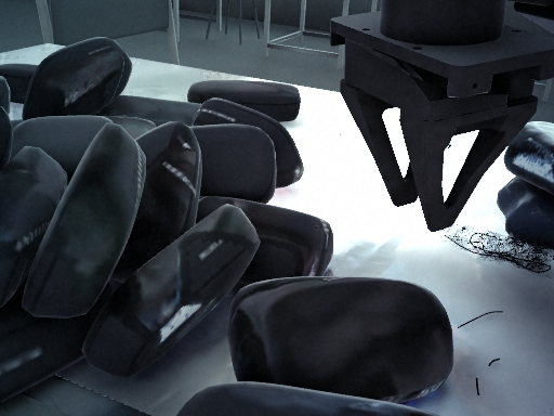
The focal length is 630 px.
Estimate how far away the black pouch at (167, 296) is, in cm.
37.2
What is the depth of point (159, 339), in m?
0.323
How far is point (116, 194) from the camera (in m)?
0.321
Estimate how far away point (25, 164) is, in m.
0.360
